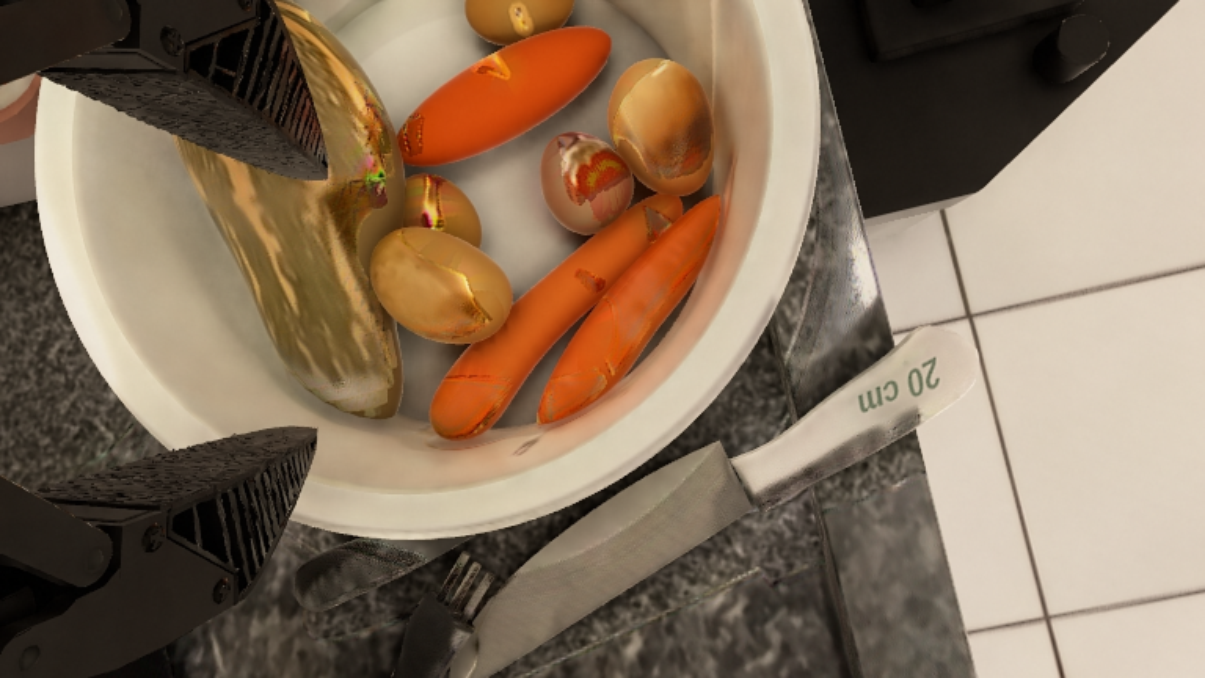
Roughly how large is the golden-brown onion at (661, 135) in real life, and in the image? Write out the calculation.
Real size ≈ 5.2 cm
Endpoints: (661, 58), (661, 194)
Size in pixels = 194 − 58 = 136 px
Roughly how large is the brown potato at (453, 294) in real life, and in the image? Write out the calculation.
Real size ≈ 5.6 cm
Endpoints: (371, 253), (505, 320)
Size in pixels = √((505 − 371)² + (320 − 253)²) = 150 px
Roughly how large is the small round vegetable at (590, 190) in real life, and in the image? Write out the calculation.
Real size ≈ 4.1 cm
Endpoints: (546, 146), (617, 217)
Size in pixels = √((617 − 546)² + (217 − 146)²) = 100 px
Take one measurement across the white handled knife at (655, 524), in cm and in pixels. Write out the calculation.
Real size ≈ 23.1 cm
Endpoints: (475, 629), (969, 343)
Size in pixels = √((969 − 475)² + (629 − 343)²) = 571 px
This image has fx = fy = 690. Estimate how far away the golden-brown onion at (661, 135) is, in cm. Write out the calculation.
Distance = focal length × real size ÷ size in pixels = 690 × 5.2 ÷ 136 = 26.4 cm
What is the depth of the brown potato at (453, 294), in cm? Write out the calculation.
Distance = focal length × real size ÷ size in pixels = 690 × 5.6 ÷ 150 = 25.8 cm
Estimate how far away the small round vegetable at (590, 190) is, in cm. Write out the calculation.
Distance = focal length × real size ÷ size in pixels = 690 × 4.1 ÷ 100 = 28.3 cm
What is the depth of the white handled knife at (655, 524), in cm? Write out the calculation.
Distance = focal length × real size ÷ size in pixels = 690 × 23.1 ÷ 571 = 27.9 cm
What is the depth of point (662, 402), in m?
0.207
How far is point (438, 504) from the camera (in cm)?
21.2
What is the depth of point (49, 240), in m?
0.227
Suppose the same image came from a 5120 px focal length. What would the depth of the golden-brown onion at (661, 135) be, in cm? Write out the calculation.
Distance = focal length × real size ÷ size in pixels = 5120 × 5.2 ÷ 136 = 195.8 cm
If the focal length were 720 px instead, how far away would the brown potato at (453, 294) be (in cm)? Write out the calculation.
Distance = focal length × real size ÷ size in pixels = 720 × 5.6 ÷ 150 = 26.9 cm
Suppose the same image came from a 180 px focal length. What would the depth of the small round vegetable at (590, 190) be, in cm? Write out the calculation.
Distance = focal length × real size ÷ size in pixels = 180 × 4.1 ÷ 100 = 7.4 cm
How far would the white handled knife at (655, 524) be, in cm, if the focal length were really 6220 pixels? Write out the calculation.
Distance = focal length × real size ÷ size in pixels = 6220 × 23.1 ÷ 571 = 251.6 cm
